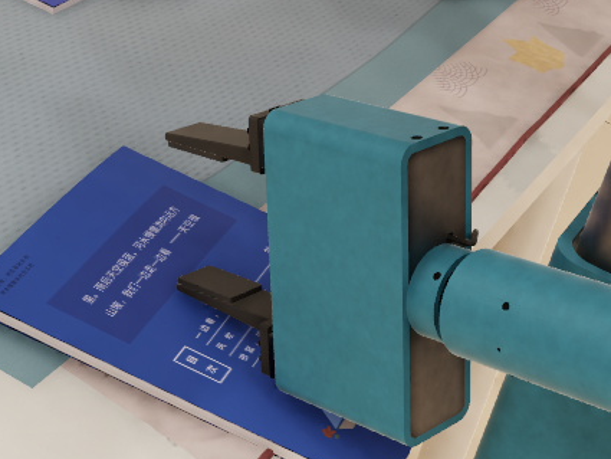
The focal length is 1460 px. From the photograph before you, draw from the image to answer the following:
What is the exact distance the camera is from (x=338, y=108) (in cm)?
65.2

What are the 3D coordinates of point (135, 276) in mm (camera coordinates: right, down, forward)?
(-88, 25, 754)

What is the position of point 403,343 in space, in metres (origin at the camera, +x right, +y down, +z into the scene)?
(0.042, 0.049, 0.628)

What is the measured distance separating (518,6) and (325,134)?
0.58 metres

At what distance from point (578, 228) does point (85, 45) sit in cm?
37.5

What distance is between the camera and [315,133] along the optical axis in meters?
0.63

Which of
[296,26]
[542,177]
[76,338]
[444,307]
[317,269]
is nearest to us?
[444,307]

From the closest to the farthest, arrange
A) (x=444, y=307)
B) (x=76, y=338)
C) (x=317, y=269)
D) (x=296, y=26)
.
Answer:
(x=444, y=307), (x=317, y=269), (x=76, y=338), (x=296, y=26)

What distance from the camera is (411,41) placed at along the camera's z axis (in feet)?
3.52

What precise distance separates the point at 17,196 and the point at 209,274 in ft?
0.41

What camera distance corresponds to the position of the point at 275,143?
650 millimetres

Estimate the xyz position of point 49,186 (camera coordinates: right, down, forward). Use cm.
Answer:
(-14.3, -2.4, 81.6)

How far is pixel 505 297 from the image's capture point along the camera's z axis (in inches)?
23.08

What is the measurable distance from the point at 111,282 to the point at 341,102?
16.6cm

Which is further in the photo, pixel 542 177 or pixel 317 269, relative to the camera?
pixel 542 177

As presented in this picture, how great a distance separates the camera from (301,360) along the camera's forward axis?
0.68 m

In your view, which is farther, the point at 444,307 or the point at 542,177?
the point at 542,177

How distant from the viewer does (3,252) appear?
2.435 feet

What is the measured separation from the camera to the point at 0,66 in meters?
0.91

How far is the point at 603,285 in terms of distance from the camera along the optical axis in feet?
1.89

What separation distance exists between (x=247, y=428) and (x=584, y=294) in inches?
7.56

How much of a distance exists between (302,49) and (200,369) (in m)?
0.37
